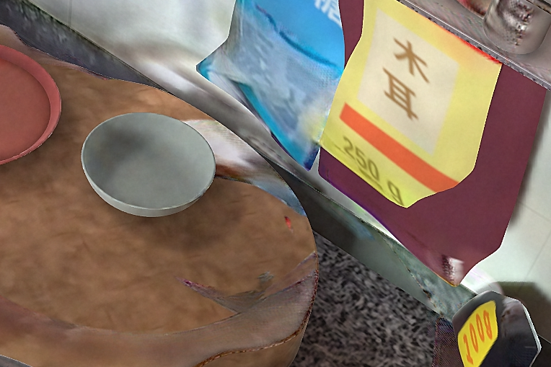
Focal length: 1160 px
The small grey bowl at (151, 148) is roughly 13cm across.
The distance from the camera to the maroon pouch at (451, 249) comes out to 109cm.
